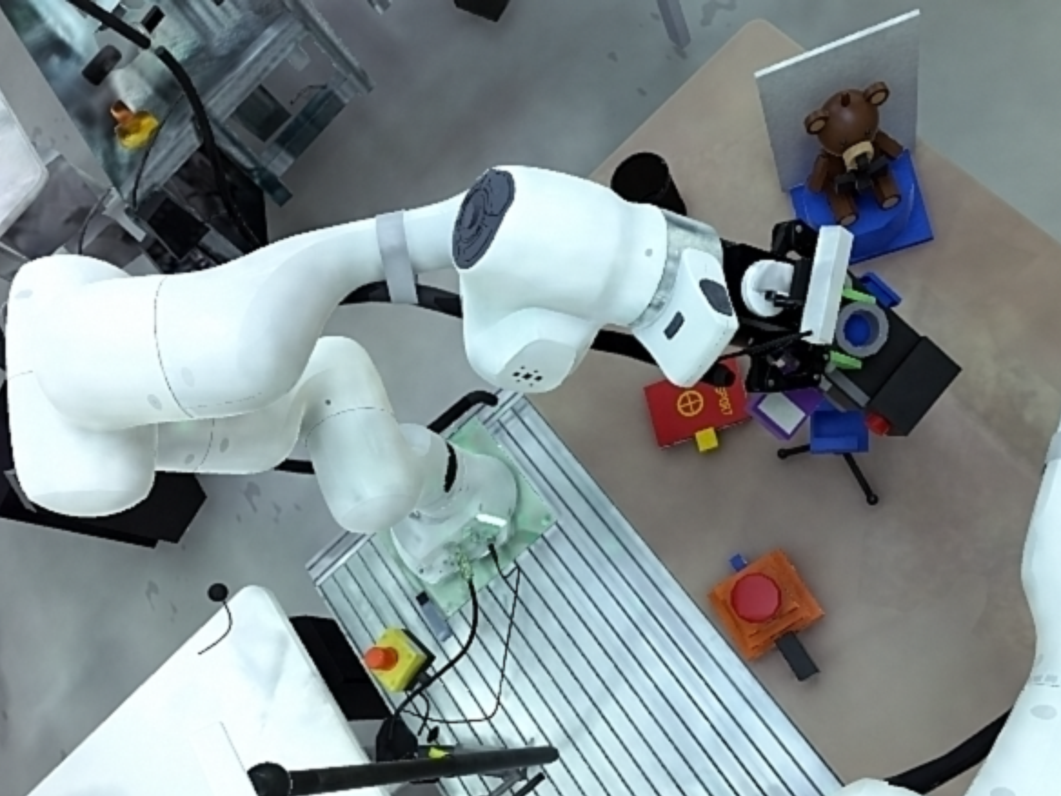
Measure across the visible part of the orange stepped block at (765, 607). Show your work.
True span ≈ 16.8 cm
Edges: (733, 558), (811, 677)
Span in pixels = √((811 - 733)² + (677 - 558)²) = 142 px
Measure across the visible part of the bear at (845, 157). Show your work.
True span ≈ 9.9 cm
Edges: (813, 165), (901, 145)
Span in pixels = √((901 - 813)² + (165 - 145)²) = 90 px
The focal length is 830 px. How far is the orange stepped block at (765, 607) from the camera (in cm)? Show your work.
Distance from the camera = focal length · true span / span in pixels = 830 · 16.8 / 142 = 98.2 cm
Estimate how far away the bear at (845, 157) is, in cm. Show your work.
Distance from the camera = focal length · true span / span in pixels = 830 · 9.9 / 90 = 91.3 cm
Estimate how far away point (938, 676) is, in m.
0.923
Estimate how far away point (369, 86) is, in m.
1.787
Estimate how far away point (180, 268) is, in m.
1.821
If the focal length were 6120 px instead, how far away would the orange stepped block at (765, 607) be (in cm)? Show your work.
Distance from the camera = focal length · true span / span in pixels = 6120 · 16.8 / 142 = 724.1 cm
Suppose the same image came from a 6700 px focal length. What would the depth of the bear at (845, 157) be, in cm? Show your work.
Distance from the camera = focal length · true span / span in pixels = 6700 · 9.9 / 90 = 737.0 cm
